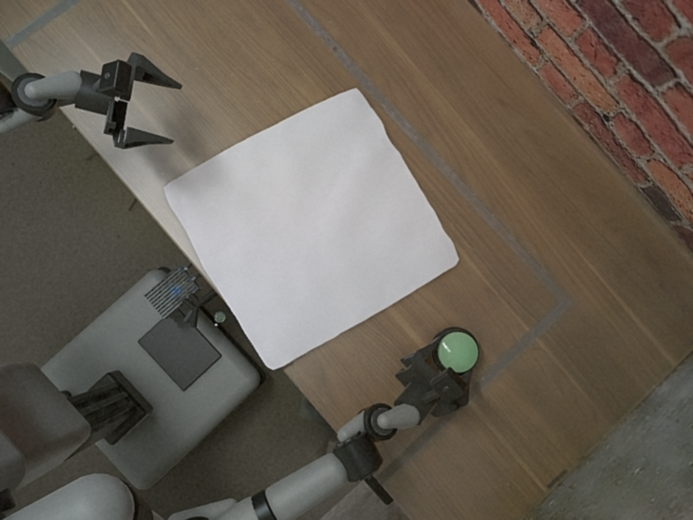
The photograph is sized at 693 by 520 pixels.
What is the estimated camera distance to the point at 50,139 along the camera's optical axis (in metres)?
1.91

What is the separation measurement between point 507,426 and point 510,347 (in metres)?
0.14

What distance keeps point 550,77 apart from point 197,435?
1.32m

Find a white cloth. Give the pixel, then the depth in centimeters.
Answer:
[345,217], 106.8 centimeters

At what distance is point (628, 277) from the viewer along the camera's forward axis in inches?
43.44

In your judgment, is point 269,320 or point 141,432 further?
point 141,432

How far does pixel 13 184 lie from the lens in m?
1.89

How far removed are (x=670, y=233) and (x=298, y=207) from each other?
72.2cm

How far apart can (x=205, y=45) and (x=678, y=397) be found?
1.07m

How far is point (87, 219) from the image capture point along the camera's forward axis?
6.218 ft

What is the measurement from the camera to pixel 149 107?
3.510ft

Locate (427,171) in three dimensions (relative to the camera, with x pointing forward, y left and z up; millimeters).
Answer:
(1096, -153, 167)

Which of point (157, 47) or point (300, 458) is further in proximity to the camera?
point (300, 458)

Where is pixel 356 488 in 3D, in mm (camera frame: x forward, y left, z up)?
(1846, -33, -732)

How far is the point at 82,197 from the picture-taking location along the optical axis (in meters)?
1.90

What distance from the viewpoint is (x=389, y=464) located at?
1037mm

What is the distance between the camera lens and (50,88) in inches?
31.86

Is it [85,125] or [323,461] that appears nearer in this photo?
[323,461]
